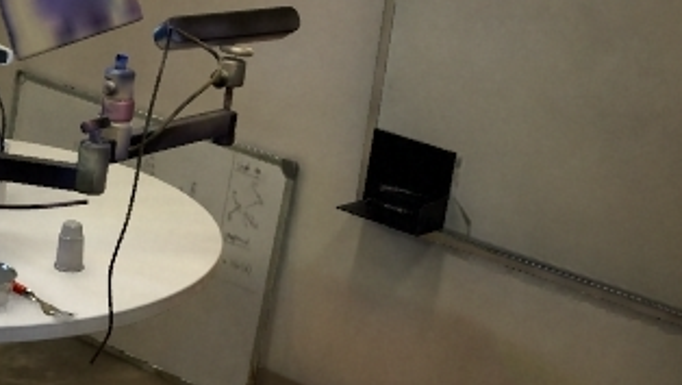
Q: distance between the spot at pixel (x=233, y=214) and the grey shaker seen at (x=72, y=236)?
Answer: 1.30 meters
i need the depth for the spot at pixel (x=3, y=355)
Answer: 3.64 meters
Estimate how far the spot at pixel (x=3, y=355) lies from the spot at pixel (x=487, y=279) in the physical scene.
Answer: 1.24 meters
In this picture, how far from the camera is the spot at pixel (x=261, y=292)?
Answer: 3.45 meters
